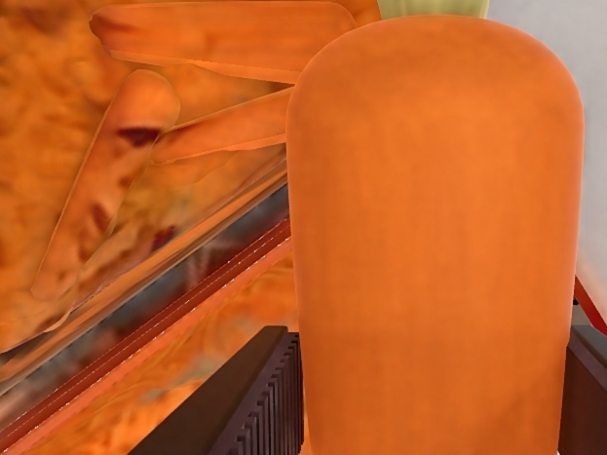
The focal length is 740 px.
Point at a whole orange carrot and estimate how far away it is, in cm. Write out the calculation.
Pixel: (410, 388)
Endpoints: (291, 230), (578, 230)
Size in pixels = 578 - 291 = 287 px
Actual size ~ 4.8 cm
Depth = focal length * actual size / size in pixels = 740 * 4.8 / 287 = 12.4 cm
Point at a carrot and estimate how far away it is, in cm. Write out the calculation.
Pixel: (121, 168)
Endpoints: (35, 298), (164, 77)
Size in pixels = sqrt((164 - 35)**2 + (298 - 77)**2) = 256 px
Actual size ~ 13.5 cm
Depth = focal length * actual size / size in pixels = 740 * 13.5 / 256 = 39.0 cm
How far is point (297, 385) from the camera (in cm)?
13.3
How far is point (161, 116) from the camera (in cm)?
39.3
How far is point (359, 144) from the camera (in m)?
0.111
